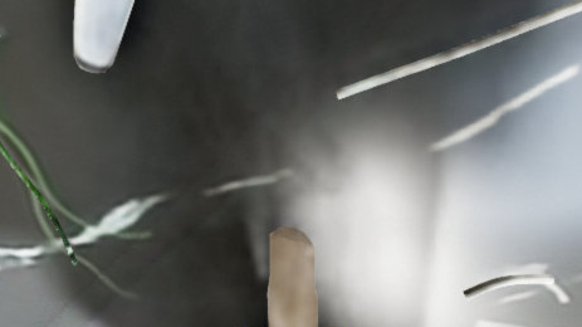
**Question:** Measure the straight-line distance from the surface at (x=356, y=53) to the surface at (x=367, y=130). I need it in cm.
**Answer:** Just about 1.2 cm.

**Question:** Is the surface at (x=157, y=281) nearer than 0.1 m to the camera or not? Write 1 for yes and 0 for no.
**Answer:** 1

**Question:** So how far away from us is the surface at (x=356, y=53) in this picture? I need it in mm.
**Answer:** Approximately 68 mm.

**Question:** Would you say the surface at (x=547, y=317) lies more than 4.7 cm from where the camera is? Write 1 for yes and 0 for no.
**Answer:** 1

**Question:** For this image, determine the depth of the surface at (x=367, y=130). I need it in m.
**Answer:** Close to 0.073 m.

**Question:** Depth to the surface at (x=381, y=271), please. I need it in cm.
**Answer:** Around 8.5 cm.

